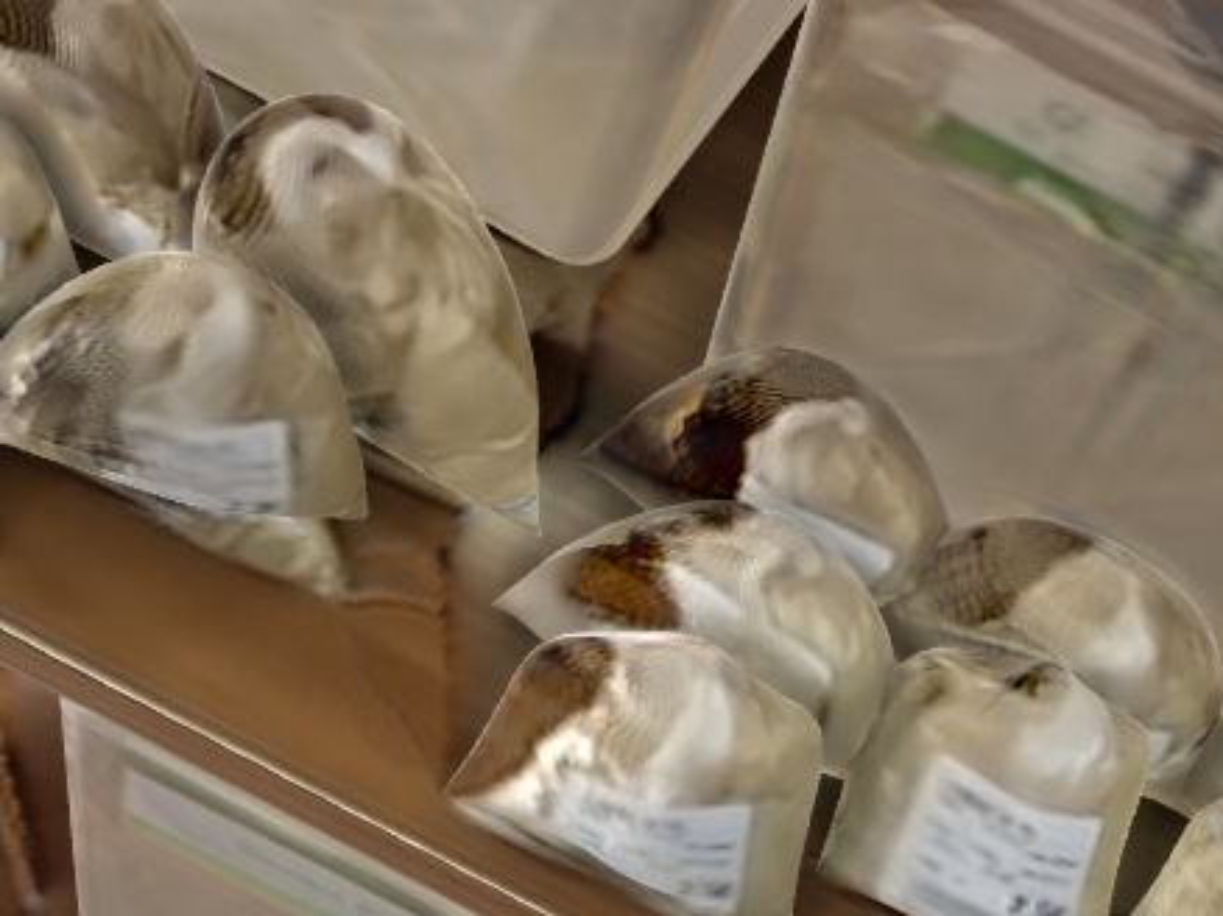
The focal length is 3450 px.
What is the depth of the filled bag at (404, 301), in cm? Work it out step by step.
Physical span ≈ 9.8 cm
Opposite edges: (243, 121), (535, 449)
Span in the image = √((535 - 243)² + (449 - 121)²) = 439 px
Distance = focal length × physical span / span in the image = 3450 × 9.8 / 439 = 77.0 cm
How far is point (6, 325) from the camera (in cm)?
76.0
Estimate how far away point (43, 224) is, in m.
0.759
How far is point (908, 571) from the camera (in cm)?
76.7
